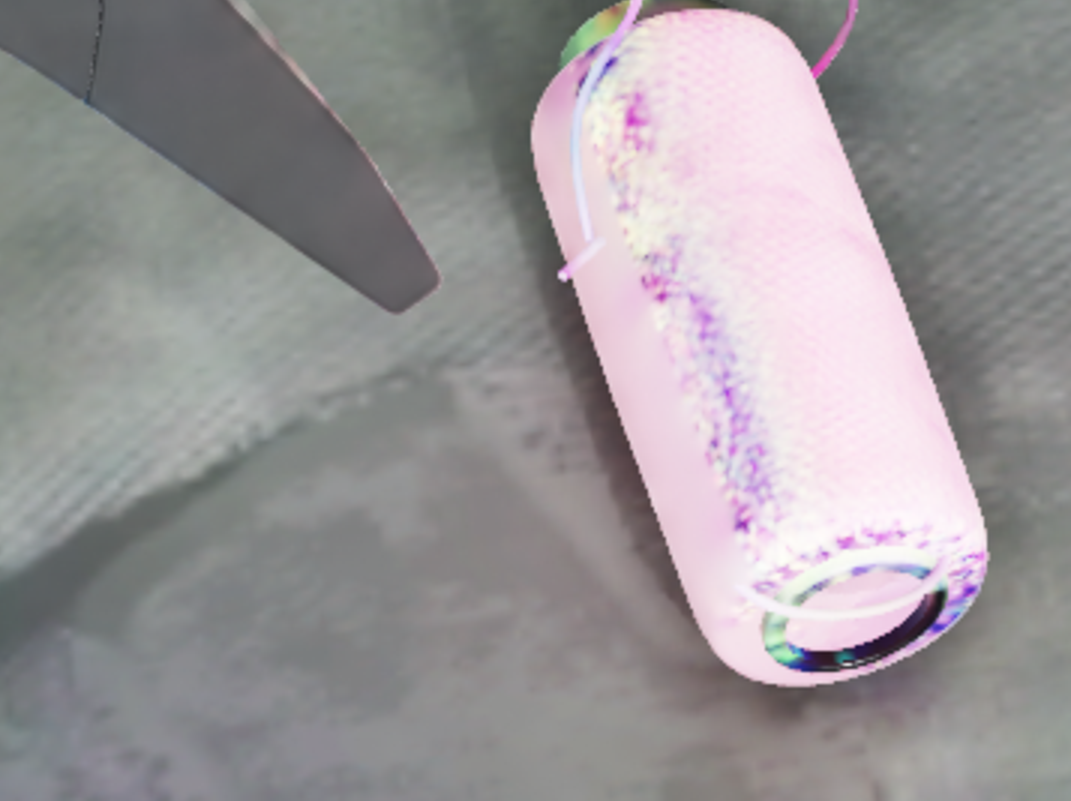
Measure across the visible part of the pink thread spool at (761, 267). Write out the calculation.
Physical size: about 2.0 cm
Edge pixels: (582, 309), (878, 241)
Size in the image = sqrt((878 - 582)^2 + (309 - 241)^2) = 304 px
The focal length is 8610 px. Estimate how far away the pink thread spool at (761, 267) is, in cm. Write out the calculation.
Depth = focal length * physical size / size in the image = 8610 * 2.0 / 304 = 56.6 cm
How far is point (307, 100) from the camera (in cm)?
53.6
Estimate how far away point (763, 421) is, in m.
0.561
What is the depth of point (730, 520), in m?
0.560
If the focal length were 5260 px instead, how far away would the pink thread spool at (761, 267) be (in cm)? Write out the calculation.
Depth = focal length * physical size / size in the image = 5260 * 2.0 / 304 = 34.6 cm
